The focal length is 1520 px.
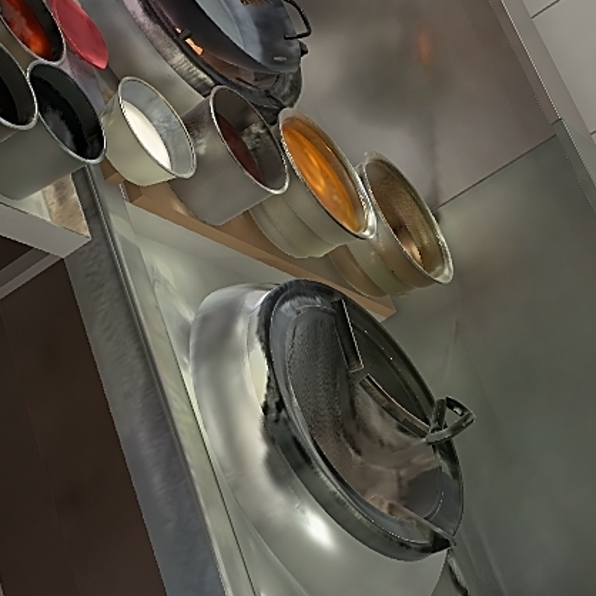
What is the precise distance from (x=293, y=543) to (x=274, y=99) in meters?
0.90

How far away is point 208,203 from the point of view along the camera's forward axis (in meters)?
2.35

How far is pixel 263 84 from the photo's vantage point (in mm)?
2806

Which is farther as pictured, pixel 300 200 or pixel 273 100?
pixel 273 100

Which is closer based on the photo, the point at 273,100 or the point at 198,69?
the point at 198,69

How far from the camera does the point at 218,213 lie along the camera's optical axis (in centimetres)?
237.5

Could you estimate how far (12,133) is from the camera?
1929mm

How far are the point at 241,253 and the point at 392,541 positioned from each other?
1.838 ft

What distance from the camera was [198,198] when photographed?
2.35m

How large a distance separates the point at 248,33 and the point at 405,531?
1023 millimetres

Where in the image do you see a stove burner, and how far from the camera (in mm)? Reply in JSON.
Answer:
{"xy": [347, 486], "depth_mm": 2239}

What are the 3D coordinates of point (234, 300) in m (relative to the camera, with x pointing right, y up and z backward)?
(-0.099, -0.003, -2.383)

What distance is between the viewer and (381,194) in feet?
9.48

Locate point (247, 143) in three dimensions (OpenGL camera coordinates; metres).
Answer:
(-0.083, 0.252, -2.484)

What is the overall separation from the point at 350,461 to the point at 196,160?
1.907ft

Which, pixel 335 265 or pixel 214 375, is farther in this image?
pixel 335 265

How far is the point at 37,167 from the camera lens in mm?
2033

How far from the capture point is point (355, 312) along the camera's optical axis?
2561 mm
